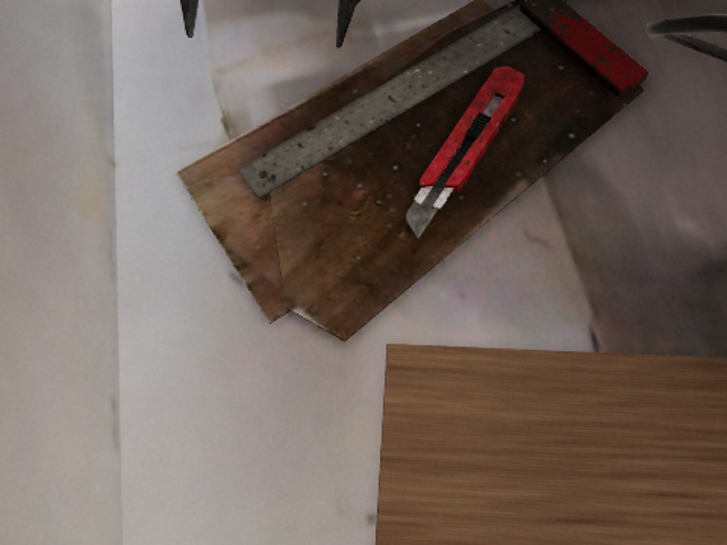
> If you stretched a string from the red utility knife seen at (503, 84) straight to the surface at (367, 140), how long would it be?
(A) 80 mm
(B) 114 mm
(B)
> How far into the scene is the grey metal square seen at (499, 38), counting from the camera?
(A) 631 mm
(B) 424 mm
(C) 1400 mm
(D) 940 mm
(A)
> Which has the larger distance to the camera, the surface at (64, 289) or the brown wood board seen at (359, 191)?
(A) the brown wood board seen at (359, 191)
(B) the surface at (64, 289)
(A)
> the surface at (283, 418) or the red utility knife seen at (503, 84) nearer to camera
(A) the red utility knife seen at (503, 84)
(B) the surface at (283, 418)
(B)
> Which is farther out, the surface at (600, 47) or the surface at (203, 385)?
(A) the surface at (203, 385)
(B) the surface at (600, 47)
(B)
> If you stretched a string from the surface at (64, 289) straight to the brown wood board seen at (359, 191), how long would it be?
(A) 347 mm
(B) 225 mm
(B)
> how far is it the surface at (530, 288) to the grey metal square seen at (499, 38)
(A) 224 mm
(B) 115 mm
(A)
